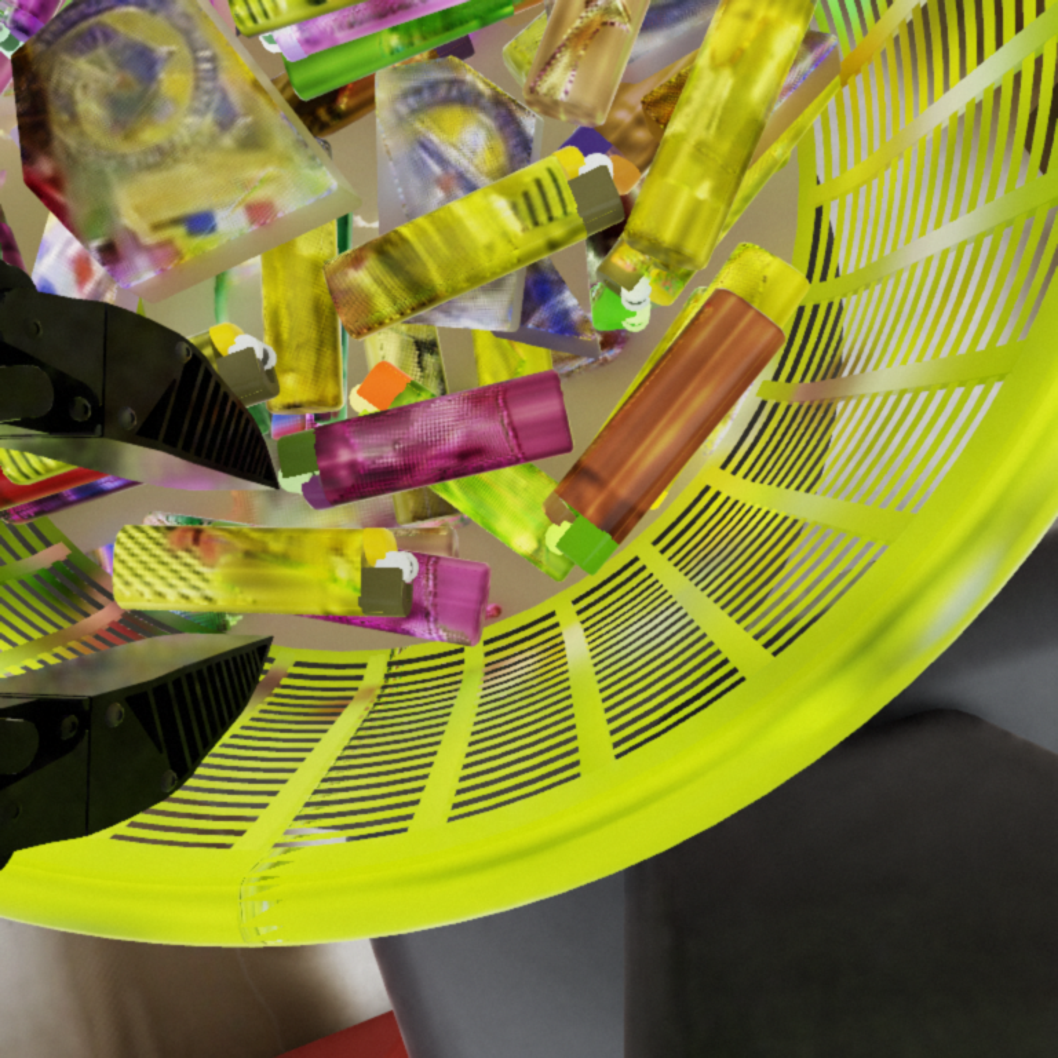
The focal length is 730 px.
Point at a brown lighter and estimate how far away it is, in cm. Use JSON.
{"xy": [633, 482], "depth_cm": 17.9}
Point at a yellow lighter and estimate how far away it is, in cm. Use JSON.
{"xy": [170, 568], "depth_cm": 18.2}
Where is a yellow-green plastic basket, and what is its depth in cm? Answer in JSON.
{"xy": [642, 788], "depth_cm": 11.7}
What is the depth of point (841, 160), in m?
0.198
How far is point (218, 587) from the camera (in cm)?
18.1
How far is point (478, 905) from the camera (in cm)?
12.0
